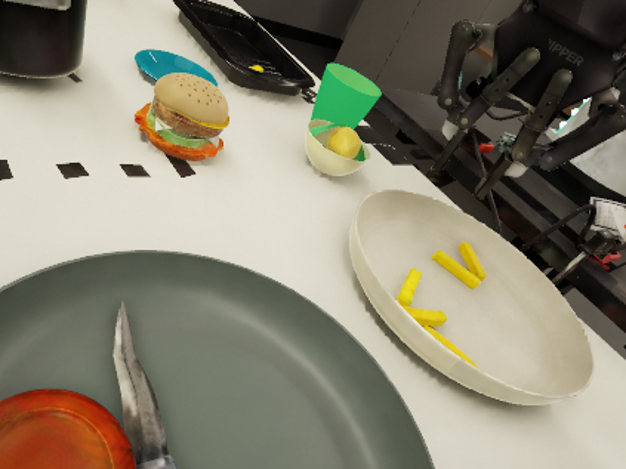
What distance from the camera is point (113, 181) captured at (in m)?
0.358

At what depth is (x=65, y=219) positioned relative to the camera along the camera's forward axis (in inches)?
12.06

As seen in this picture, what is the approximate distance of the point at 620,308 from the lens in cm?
55.1

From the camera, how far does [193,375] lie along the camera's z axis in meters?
0.255

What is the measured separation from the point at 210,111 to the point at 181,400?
0.259m

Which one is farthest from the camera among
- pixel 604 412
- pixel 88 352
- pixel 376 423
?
pixel 604 412

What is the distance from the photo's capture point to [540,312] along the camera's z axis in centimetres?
48.5

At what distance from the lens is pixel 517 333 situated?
1.480 ft

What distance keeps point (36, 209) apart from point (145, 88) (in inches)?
9.59

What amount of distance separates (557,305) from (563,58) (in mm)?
265

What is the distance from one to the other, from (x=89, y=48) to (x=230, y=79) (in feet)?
0.565

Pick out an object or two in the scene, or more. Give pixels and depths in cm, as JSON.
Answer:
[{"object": "green cup", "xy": [339, 85], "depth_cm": 55.9}, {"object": "toy hamburger", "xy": [199, 114], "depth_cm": 40.0}, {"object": "yellow chip", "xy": [413, 280], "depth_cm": 41.7}, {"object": "black grill pan", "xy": [224, 39], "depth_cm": 73.0}]

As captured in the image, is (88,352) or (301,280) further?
(301,280)

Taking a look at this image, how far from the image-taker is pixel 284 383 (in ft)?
0.921

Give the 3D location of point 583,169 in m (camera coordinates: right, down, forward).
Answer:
(0.390, -0.093, 0.686)

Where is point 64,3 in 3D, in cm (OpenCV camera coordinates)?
(-19.5, -18.1, 35.6)

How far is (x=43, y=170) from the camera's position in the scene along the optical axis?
33.2 centimetres

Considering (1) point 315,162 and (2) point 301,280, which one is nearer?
(2) point 301,280
